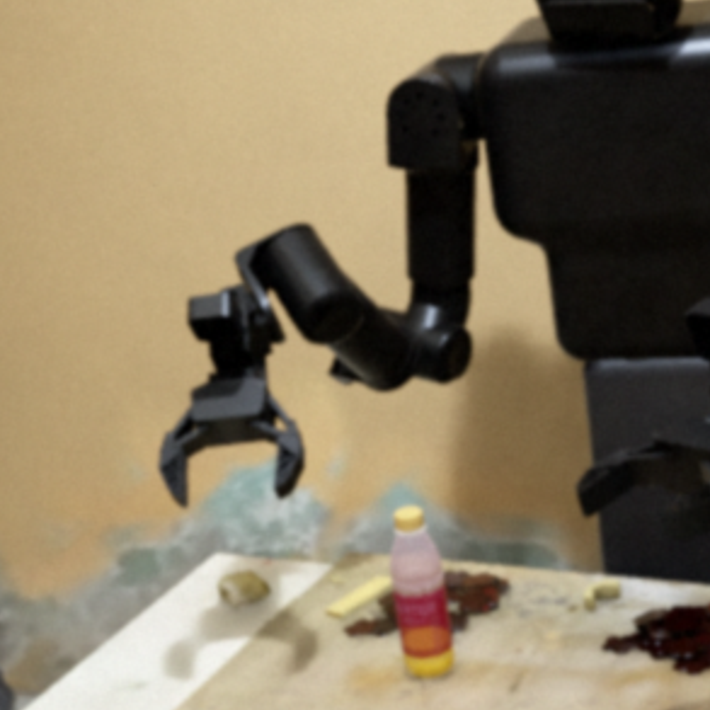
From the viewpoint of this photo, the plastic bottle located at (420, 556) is 154 cm away.
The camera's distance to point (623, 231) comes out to 168 cm.
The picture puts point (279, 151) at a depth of 237 cm.
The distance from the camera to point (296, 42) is 231 cm.
